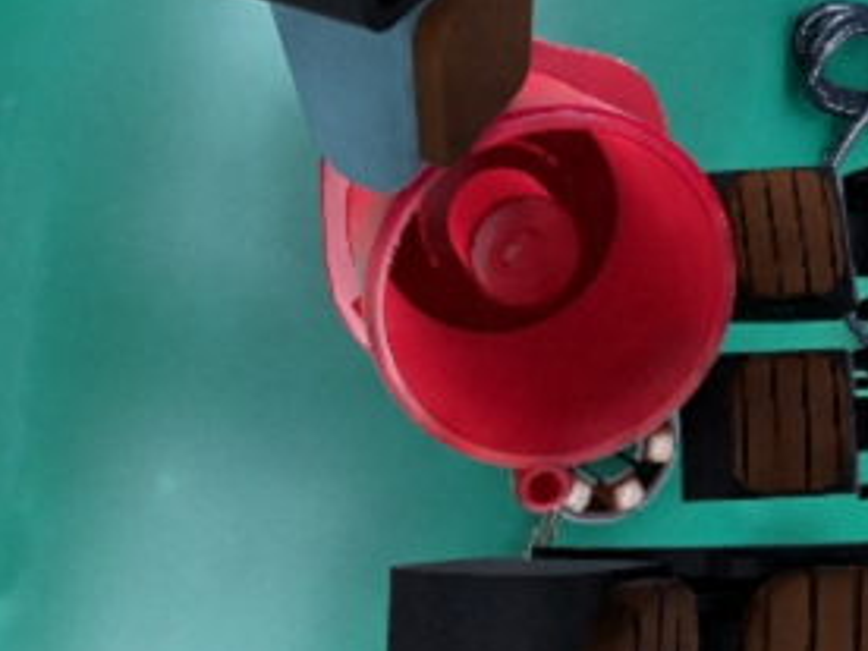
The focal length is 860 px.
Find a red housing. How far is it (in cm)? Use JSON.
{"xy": [595, 209], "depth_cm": 13.2}
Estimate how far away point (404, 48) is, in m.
0.07
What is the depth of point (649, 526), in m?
0.20
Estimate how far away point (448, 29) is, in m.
0.07
